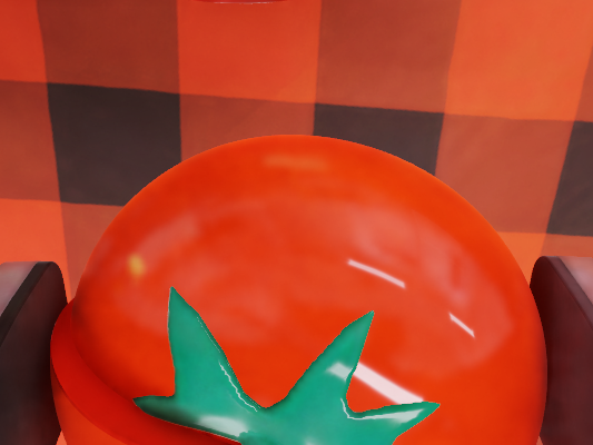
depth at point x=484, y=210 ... 24 centimetres
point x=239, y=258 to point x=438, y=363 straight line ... 2 centimetres
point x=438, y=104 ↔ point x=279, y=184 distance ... 16 centimetres
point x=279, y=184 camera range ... 8 centimetres
